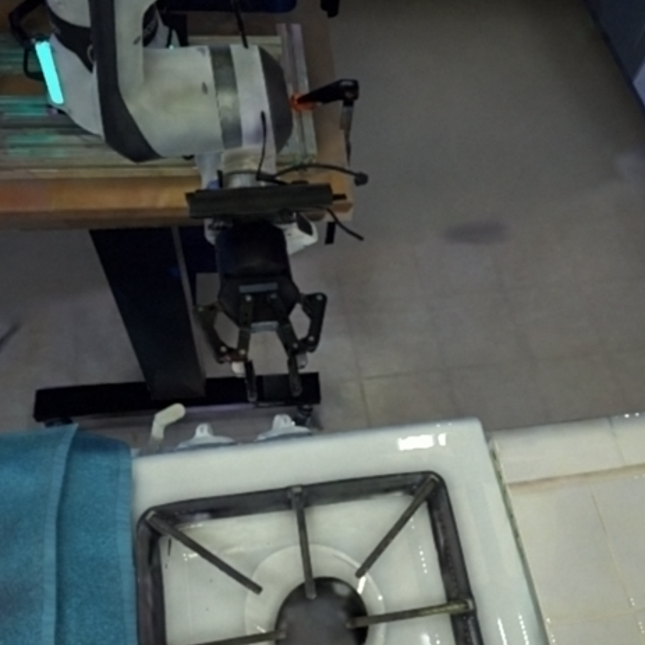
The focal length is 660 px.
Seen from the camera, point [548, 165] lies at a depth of 2088 millimeters.
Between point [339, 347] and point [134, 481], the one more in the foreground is point [134, 481].
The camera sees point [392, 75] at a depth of 2256 millimeters.
